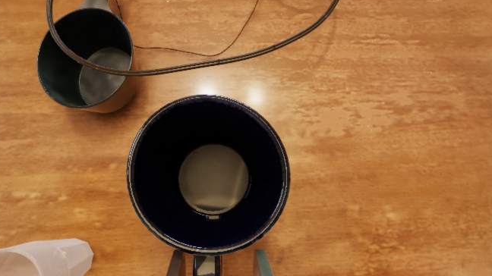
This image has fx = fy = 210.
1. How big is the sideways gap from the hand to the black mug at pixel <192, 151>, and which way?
left: 0.026 m
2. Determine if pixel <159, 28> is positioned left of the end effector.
yep
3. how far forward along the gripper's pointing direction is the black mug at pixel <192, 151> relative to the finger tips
0.085 m
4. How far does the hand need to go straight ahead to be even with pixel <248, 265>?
0.044 m
